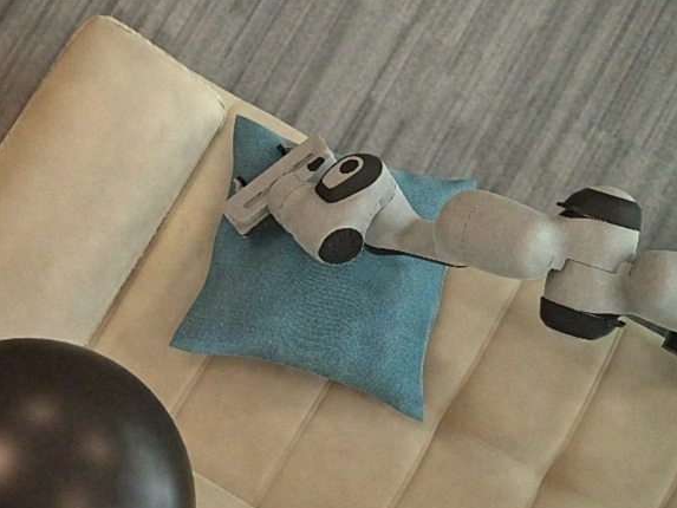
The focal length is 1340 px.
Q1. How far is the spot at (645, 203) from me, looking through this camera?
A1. 2.75m.

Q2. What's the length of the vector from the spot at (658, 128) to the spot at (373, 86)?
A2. 0.60m.

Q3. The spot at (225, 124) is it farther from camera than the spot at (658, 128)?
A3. No.

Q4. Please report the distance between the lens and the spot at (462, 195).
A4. 1.90m.

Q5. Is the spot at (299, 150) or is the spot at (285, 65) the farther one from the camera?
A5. The spot at (285, 65).

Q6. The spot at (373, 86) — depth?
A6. 2.77m.

